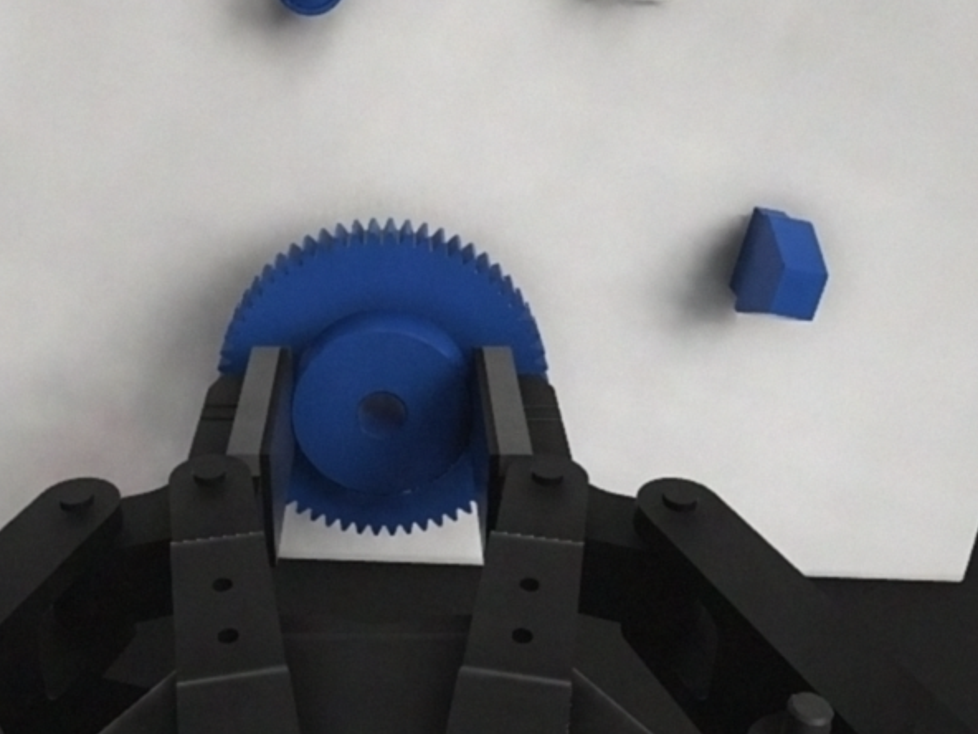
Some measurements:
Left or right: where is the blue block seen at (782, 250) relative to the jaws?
right
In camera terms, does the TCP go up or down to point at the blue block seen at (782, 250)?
up
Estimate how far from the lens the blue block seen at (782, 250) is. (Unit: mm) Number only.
220
